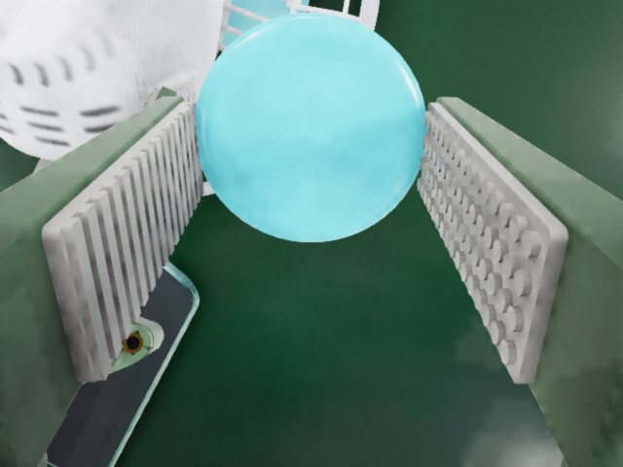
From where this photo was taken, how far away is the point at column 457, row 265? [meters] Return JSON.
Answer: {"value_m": 0.09}
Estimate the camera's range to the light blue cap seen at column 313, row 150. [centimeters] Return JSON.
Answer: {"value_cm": 12}
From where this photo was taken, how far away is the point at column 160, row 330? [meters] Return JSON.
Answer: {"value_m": 0.18}
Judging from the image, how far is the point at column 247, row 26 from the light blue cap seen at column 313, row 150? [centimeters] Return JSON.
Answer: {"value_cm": 17}
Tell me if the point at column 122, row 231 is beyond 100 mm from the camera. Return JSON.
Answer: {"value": false}
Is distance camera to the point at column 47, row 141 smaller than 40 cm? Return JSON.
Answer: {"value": true}
